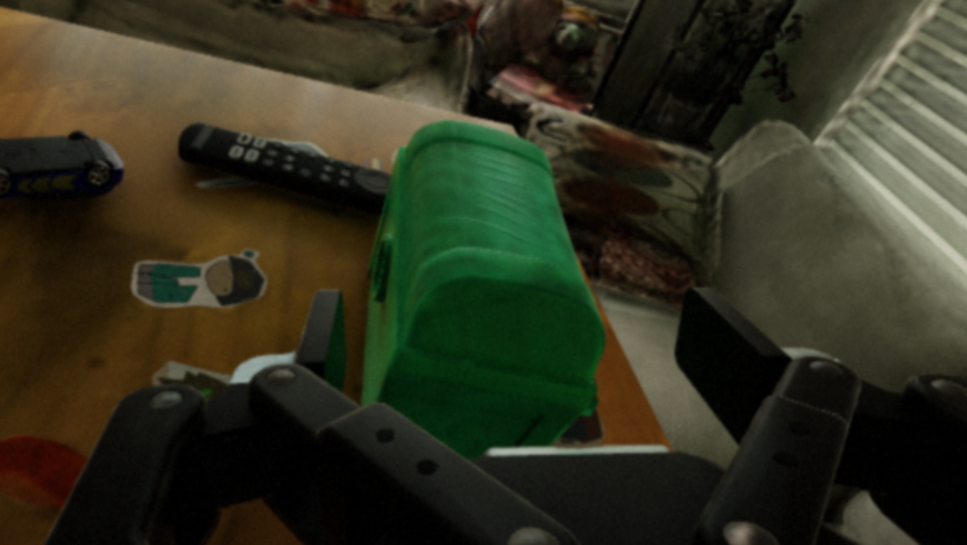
<question>what's the side-to-side gap from the fingers to the toy car at pixel (99, 161)
(in centimeters) Round it. Answer in JSON. Count right as positive.</question>
<answer>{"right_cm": -18}</answer>
<question>how far do the fingers have to go forward to get to the toy car at pixel (99, 161)
(in centimeters) Round it. Answer in JSON.</question>
<answer>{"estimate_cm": 16}</answer>
<question>Under 50 cm from my fingertips to the black remote control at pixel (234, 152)? Answer in JSON.</question>
<answer>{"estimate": true}</answer>
